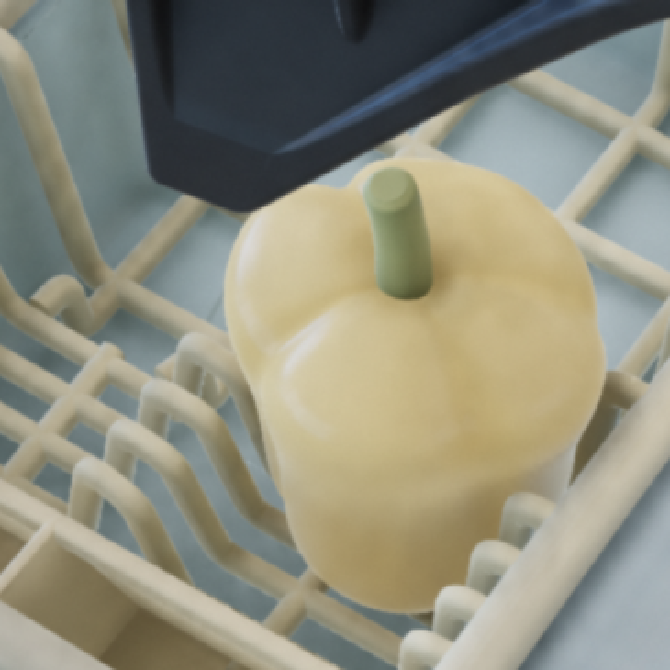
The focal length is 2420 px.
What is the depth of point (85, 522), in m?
0.351
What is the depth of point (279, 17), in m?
0.228
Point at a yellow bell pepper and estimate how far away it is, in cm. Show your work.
Position in the image: (399, 307)
Edges: (261, 429), (598, 328)
Apparent size = sqrt((598 - 261)^2 + (429 - 328)^2) = 352 px
Physical size ≈ 4.6 cm
Distance from the camera = focal length * physical size / apparent size = 2420 * 4.6 / 352 = 31.6 cm
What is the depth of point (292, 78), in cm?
23.2
